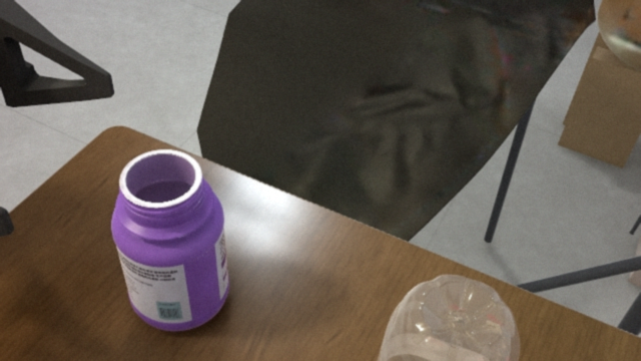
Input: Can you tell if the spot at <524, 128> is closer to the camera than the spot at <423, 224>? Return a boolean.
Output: false
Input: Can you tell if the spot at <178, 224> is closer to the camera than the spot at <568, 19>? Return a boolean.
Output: true
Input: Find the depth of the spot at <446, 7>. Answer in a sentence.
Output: From the viewpoint of this photo, the spot at <446, 7> is 1042 mm away.
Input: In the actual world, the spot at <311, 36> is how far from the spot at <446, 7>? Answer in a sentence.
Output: The distance of the spot at <311, 36> from the spot at <446, 7> is about 209 mm.
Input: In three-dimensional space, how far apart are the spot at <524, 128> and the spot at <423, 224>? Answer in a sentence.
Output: The direct distance between the spot at <524, 128> and the spot at <423, 224> works out to 369 mm.
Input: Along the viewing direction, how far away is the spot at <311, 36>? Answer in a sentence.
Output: The spot at <311, 36> has a depth from the camera of 1026 mm.
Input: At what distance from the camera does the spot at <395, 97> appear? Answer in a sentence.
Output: The spot at <395, 97> has a depth from the camera of 1054 mm.
